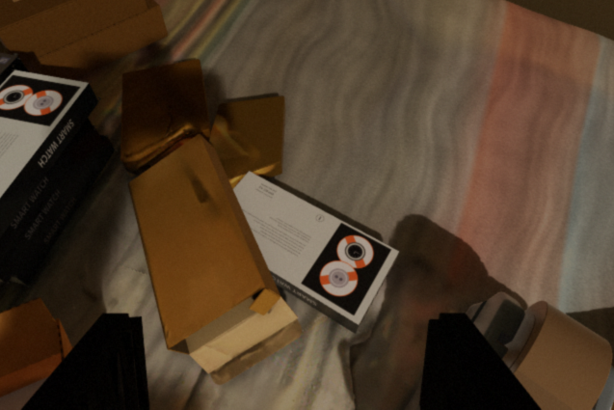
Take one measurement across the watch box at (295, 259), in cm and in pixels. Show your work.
True size ≈ 9.8 cm
Endpoints: (280, 287), (322, 210)
Size in pixels = √((322 - 280)² + (287 - 210)²) = 88 px
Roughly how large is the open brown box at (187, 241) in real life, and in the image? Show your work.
True size ≈ 24.8 cm
Endpoints: (150, 166), (249, 367)
Size in pixels = √((249 - 150)² + (367 - 166)²) = 224 px
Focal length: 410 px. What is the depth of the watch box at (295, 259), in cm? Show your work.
Depth = focal length · true size / size in pixels = 410 · 9.8 / 88 = 45.7 cm
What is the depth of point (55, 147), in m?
0.43
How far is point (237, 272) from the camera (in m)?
0.37
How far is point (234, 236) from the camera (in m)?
0.39
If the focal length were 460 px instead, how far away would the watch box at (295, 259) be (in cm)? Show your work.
Depth = focal length · true size / size in pixels = 460 · 9.8 / 88 = 51.2 cm
